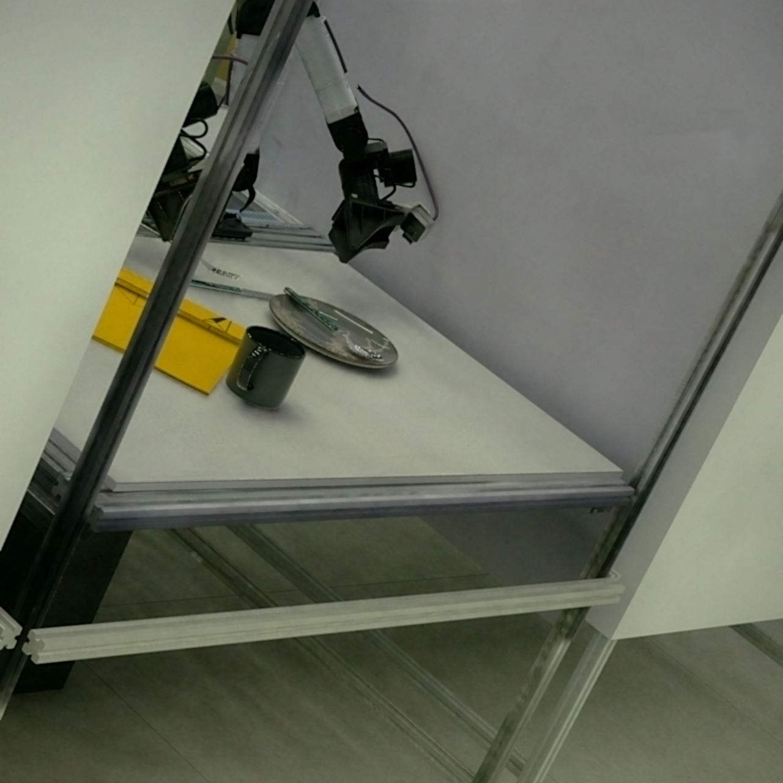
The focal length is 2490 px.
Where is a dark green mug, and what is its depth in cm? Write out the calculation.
Location: (273, 367)
Edge pixels: (236, 353), (293, 381)
Apparent size = √((293 − 236)² + (381 − 353)²) = 64 px
Physical size ≈ 8.8 cm
Distance = focal length × physical size / apparent size = 2490 × 8.8 / 64 = 342.4 cm
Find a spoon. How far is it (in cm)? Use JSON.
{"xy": [296, 297], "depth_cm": 387.6}
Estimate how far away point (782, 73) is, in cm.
375.6
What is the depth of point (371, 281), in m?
4.252
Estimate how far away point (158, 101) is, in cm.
262.9
